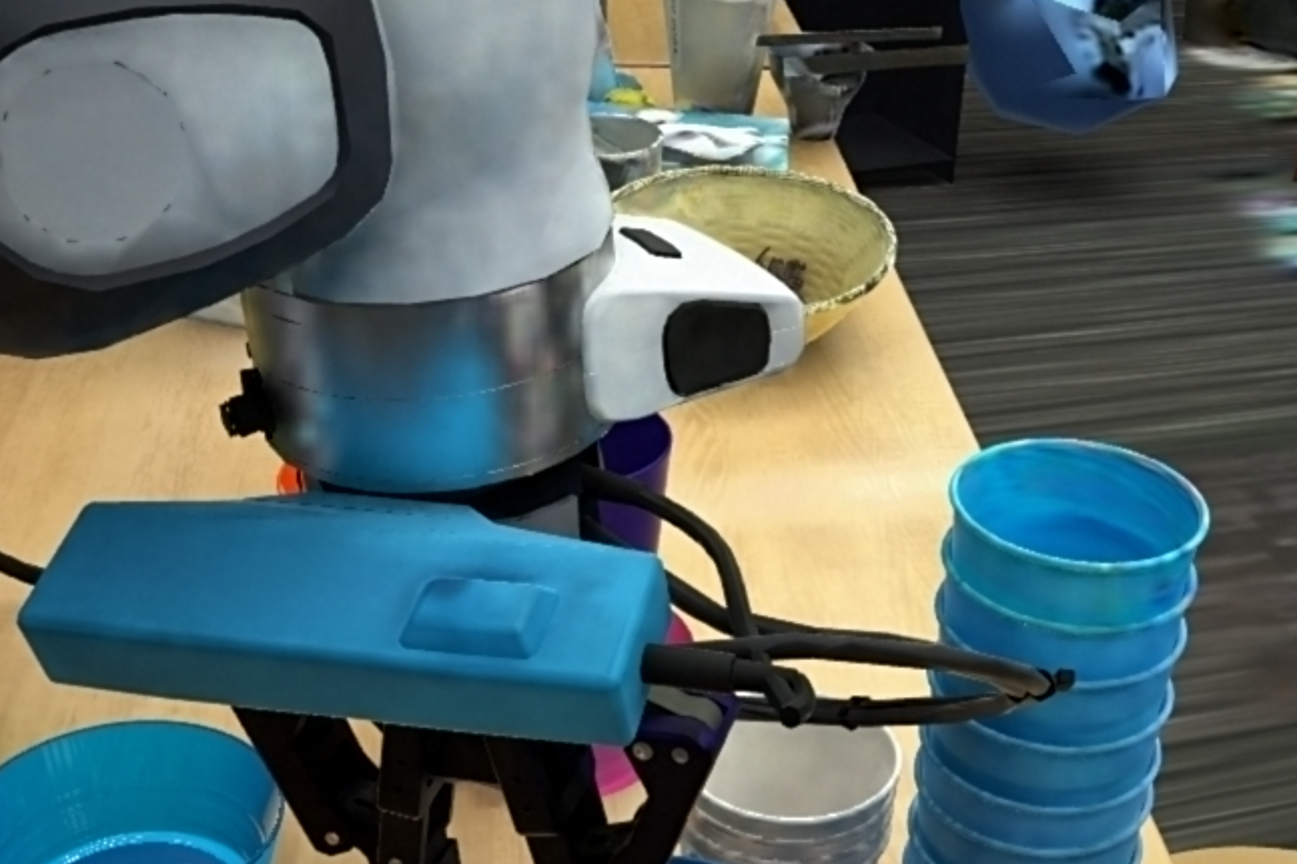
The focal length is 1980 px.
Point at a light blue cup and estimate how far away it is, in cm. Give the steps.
Position in the image: (1039, 506)
Opposite edges: (952, 508), (1194, 556)
Span in the image = sqrt((1194 - 952)^2 + (556 - 508)^2) = 247 px
Real span ≈ 7.0 cm
Distance from the camera = focal length * real span / span in the image = 1980 * 7.0 / 247 = 56.1 cm
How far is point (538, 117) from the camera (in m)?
0.42
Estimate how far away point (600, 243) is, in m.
0.45
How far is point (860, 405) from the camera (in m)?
1.20
